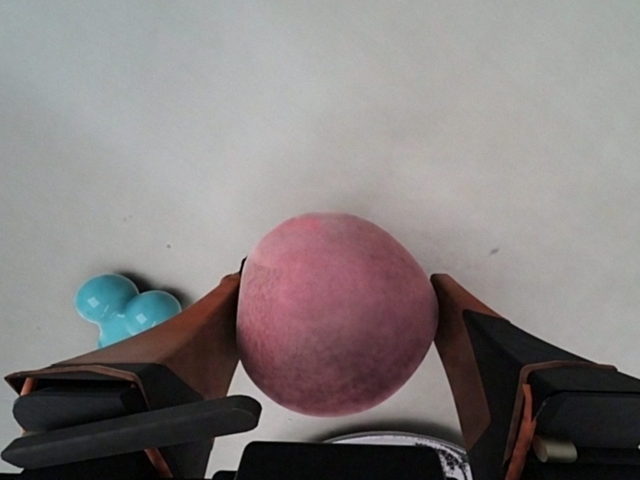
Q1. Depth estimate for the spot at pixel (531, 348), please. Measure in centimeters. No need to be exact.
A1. 7

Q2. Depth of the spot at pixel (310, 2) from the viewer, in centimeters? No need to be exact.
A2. 15

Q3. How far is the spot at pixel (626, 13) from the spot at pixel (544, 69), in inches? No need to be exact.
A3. 2

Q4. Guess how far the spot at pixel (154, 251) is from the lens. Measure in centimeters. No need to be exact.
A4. 19

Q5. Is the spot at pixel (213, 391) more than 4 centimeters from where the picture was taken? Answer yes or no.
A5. Yes

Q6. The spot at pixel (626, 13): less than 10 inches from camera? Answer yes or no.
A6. Yes

